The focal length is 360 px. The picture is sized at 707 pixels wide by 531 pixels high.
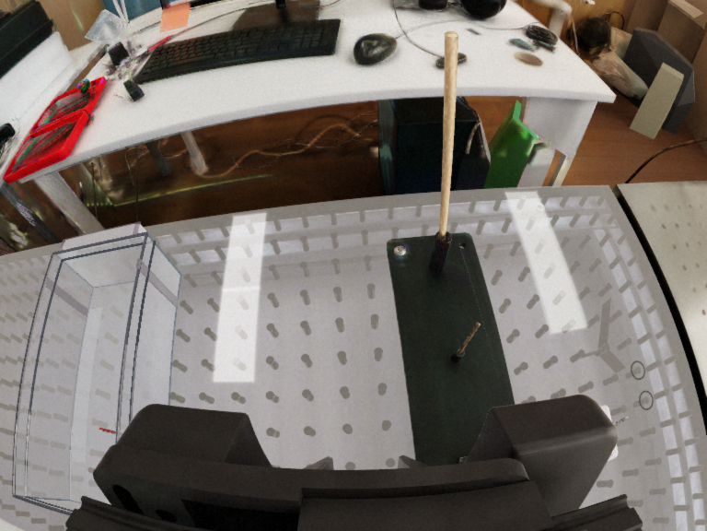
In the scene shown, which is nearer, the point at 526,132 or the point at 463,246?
the point at 463,246

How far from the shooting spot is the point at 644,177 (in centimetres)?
134.2

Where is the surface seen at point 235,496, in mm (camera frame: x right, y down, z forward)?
(-14, 27, 35)

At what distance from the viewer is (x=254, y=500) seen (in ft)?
0.116

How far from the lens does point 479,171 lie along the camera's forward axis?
965mm

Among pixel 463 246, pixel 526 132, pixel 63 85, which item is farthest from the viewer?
pixel 526 132

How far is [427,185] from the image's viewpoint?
1016 millimetres

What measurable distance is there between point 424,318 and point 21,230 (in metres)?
1.280

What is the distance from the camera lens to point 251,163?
4.830 feet

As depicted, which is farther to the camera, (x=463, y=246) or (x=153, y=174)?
(x=153, y=174)

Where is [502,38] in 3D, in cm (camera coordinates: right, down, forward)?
(31.1, -47.5, 61.7)

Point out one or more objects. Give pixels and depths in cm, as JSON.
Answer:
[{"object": "keyboard", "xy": [225, 46], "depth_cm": 61.6}, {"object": "wooden stick", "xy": [452, 40], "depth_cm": 12.5}, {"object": "mouse", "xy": [370, 46], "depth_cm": 53.0}, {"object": "red case", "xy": [54, 147], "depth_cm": 50.6}]

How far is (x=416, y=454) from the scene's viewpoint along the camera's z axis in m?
0.198

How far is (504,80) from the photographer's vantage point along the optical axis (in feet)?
1.700

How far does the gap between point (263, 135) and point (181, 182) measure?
1.403 feet

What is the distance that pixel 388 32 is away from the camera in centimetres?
62.7

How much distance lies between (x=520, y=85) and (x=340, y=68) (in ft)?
0.998
